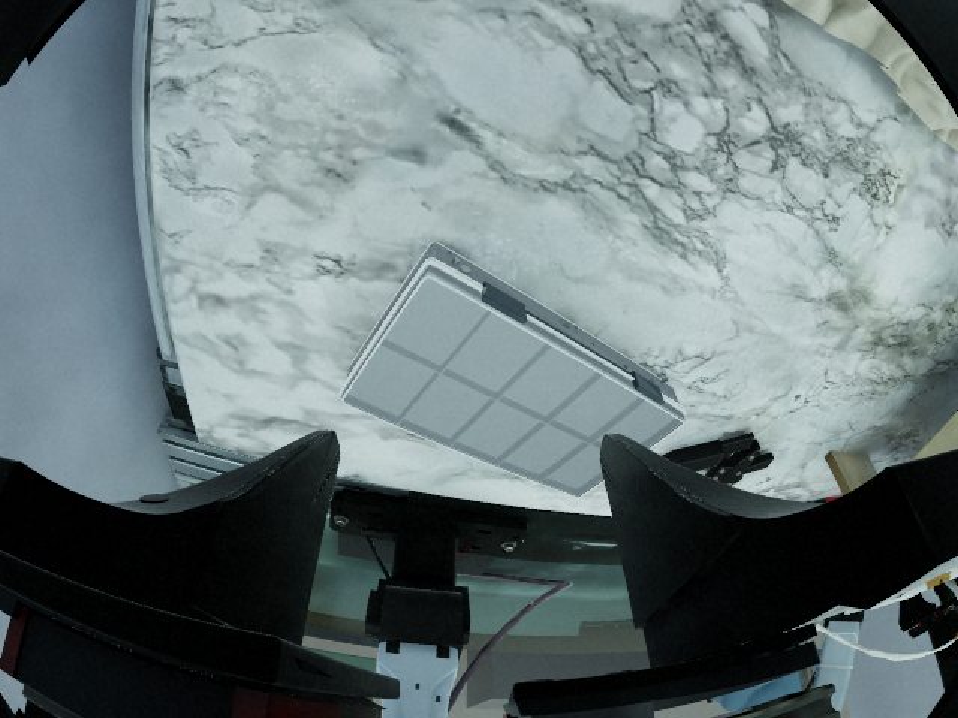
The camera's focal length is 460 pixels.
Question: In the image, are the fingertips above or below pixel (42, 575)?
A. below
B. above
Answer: B

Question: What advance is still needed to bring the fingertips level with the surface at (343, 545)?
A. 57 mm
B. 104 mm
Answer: B

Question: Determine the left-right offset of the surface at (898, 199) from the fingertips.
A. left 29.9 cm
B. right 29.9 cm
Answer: B

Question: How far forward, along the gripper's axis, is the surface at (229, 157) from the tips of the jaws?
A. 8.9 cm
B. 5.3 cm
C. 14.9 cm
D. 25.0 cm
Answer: C

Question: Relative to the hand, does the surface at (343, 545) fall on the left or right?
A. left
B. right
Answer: A

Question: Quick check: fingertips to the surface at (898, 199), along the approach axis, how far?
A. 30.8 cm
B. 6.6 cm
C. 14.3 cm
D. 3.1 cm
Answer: C

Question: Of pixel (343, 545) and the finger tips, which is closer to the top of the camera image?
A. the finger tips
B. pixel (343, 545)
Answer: A

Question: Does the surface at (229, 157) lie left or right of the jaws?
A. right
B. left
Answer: B

